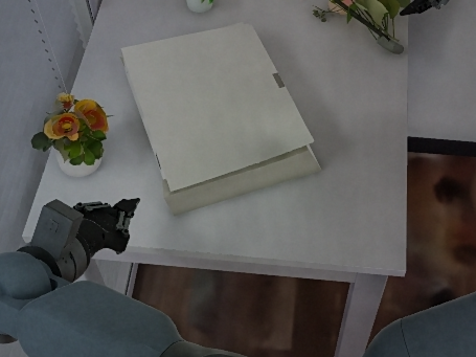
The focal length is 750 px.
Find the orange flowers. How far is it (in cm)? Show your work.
Pixel: (80, 133)
Endpoints: (45, 118), (104, 150)
Size in pixels = sqrt((104 - 45)^2 + (150 - 118)^2) = 67 px
True size ≈ 10.2 cm
Distance from the camera = focal length * true size / size in pixels = 750 * 10.2 / 67 = 114.2 cm
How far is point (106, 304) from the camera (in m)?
0.817
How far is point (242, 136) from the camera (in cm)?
121.1
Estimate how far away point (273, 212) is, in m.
1.224
